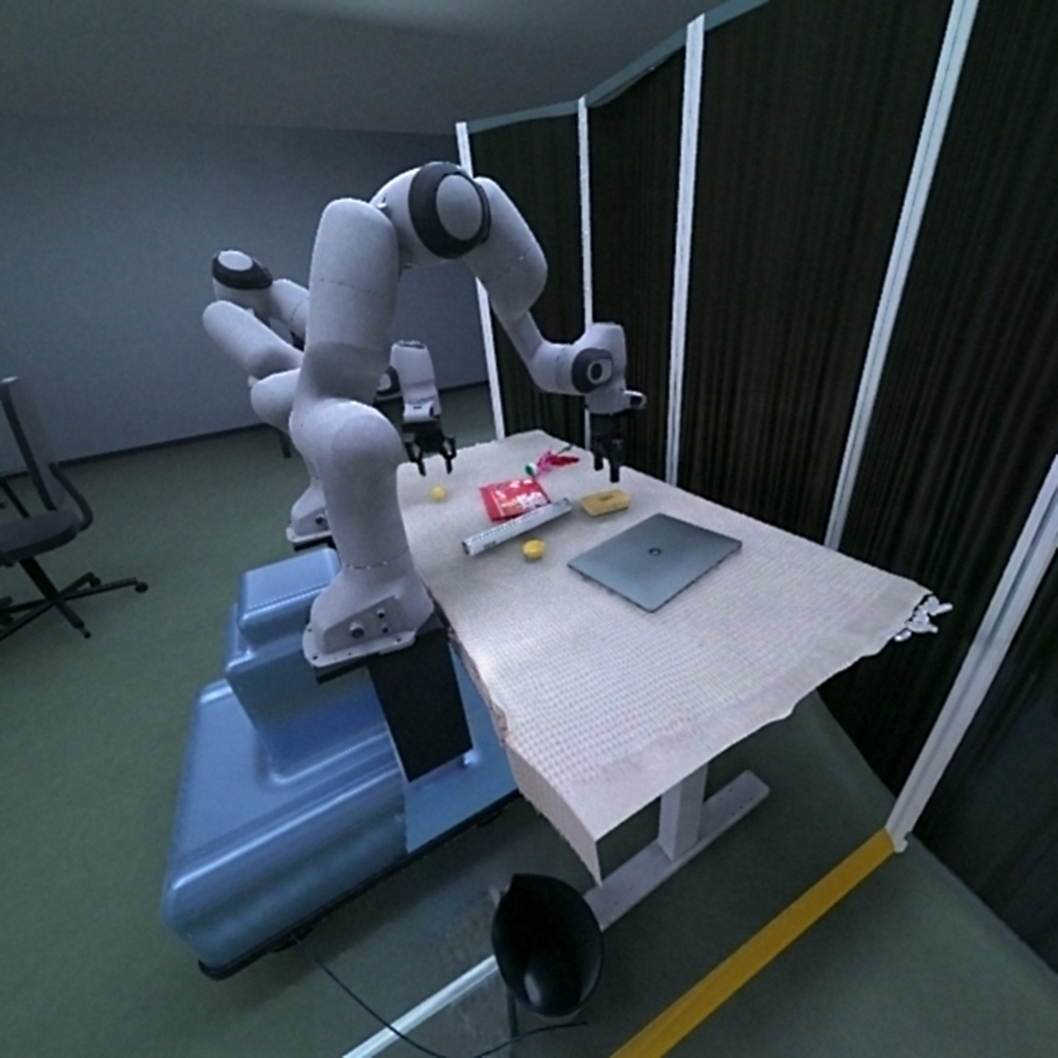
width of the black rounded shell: 0.209 m.
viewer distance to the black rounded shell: 0.933 m.
